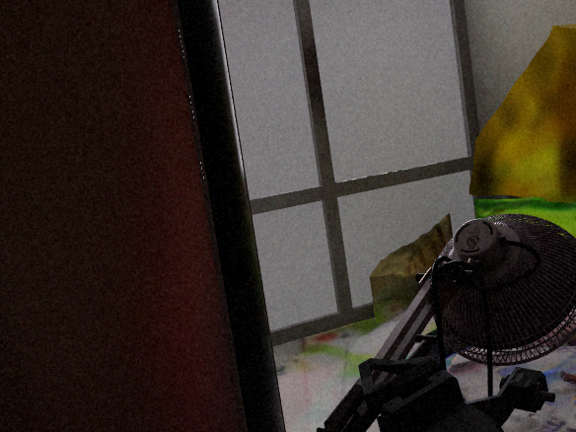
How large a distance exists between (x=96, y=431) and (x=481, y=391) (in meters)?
0.749

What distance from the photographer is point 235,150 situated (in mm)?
815

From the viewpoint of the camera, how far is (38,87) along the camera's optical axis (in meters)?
0.663

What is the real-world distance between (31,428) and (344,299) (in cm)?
185.2

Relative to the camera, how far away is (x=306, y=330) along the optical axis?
2.457m

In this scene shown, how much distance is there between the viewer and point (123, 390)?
71.0 centimetres

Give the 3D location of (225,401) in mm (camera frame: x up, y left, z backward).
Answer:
(-203, 68, -770)

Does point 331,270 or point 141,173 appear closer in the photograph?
point 141,173

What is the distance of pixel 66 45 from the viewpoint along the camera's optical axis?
663 mm

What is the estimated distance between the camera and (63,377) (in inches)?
27.67

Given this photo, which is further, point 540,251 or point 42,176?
point 540,251

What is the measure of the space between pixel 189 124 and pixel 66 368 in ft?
0.909

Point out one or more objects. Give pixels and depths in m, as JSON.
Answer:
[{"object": "black power cord", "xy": [484, 295], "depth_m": 0.775}]

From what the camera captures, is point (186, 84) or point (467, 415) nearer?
point (467, 415)

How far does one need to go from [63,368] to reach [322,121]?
1.822 metres

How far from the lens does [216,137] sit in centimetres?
76.8

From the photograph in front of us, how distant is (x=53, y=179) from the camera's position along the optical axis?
0.675m

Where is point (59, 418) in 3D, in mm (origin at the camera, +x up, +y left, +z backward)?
(-204, 230, -710)
